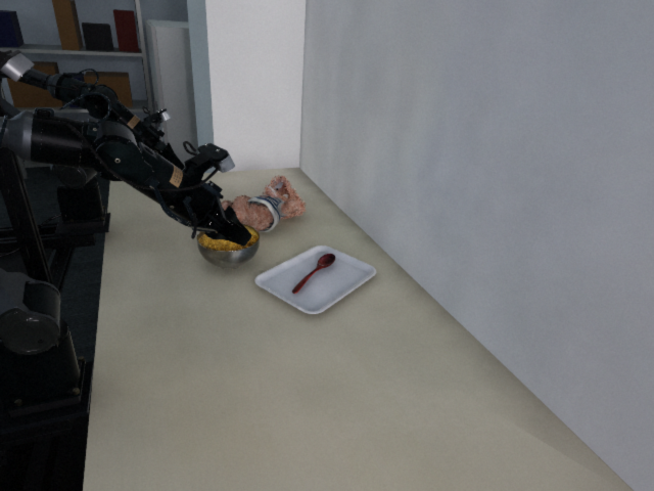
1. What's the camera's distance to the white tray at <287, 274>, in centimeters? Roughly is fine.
102
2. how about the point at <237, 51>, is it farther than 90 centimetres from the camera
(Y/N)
Y
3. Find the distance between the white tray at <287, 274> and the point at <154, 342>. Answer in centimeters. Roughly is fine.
34
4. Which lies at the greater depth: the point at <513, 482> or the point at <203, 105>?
point at <203, 105>
